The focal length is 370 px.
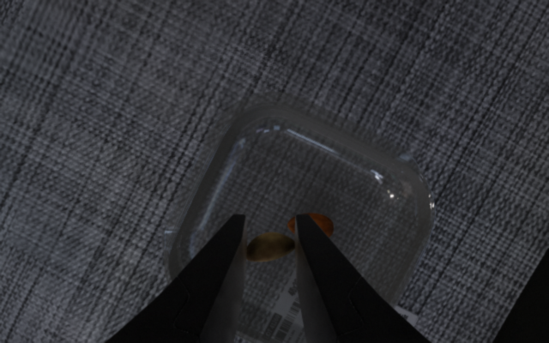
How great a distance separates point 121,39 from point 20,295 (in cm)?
12.5

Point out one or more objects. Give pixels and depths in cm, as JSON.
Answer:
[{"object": "almond", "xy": [276, 245], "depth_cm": 11.7}]

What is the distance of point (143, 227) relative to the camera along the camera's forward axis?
169mm

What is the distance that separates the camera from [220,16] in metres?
0.161

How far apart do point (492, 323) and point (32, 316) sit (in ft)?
0.691

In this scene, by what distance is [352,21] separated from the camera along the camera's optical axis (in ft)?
0.528

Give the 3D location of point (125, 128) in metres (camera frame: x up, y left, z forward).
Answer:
(0.019, 0.065, 0.165)

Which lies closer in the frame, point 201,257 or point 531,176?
point 201,257

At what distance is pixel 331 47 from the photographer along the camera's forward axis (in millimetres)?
162

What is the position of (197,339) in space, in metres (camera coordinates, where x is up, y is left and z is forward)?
(-0.030, 0.014, 0.066)

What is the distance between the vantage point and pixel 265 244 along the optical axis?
0.386 feet

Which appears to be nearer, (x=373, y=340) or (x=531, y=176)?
(x=373, y=340)

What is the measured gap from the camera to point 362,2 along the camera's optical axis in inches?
6.31

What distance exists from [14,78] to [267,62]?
110mm

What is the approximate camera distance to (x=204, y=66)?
0.163m

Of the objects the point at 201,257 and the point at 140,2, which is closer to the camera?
the point at 201,257

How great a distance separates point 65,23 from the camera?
0.529 ft

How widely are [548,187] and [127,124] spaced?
18.8 cm
